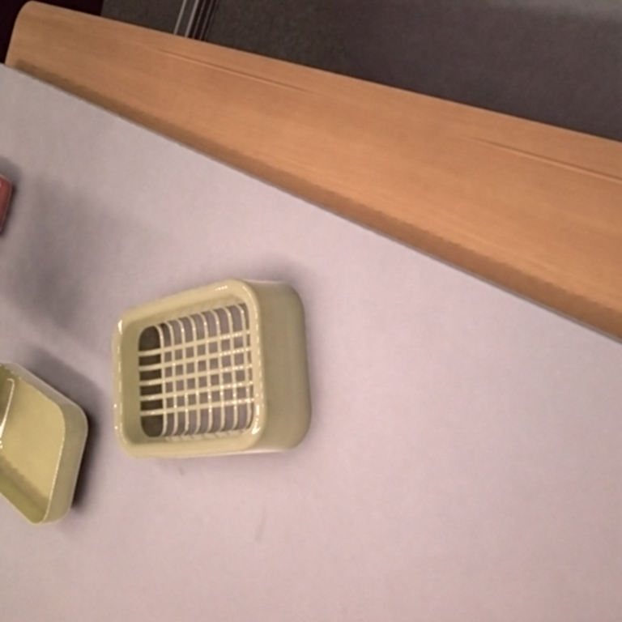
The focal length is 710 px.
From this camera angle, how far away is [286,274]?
37.7 cm

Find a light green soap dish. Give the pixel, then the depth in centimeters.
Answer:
[274,373], 34.4 centimeters

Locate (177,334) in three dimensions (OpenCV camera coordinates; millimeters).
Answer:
(-81, 14, 432)

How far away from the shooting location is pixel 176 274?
438 millimetres

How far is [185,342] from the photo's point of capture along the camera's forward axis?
402 millimetres

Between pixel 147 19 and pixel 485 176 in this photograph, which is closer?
pixel 485 176

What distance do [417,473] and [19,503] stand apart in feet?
1.023

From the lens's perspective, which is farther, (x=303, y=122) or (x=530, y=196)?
(x=303, y=122)

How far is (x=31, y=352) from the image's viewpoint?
1.791 feet

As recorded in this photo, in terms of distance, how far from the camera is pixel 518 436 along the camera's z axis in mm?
286

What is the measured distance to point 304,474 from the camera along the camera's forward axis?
35.8cm

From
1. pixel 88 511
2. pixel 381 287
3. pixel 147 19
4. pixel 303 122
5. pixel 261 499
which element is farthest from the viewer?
pixel 147 19

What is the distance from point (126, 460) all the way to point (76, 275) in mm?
143

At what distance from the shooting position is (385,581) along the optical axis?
1.054 ft

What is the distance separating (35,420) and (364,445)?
0.946ft

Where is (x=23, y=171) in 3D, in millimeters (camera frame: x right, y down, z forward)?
(-232, -113, 578)

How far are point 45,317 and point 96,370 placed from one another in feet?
0.267

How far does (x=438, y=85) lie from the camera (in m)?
0.610
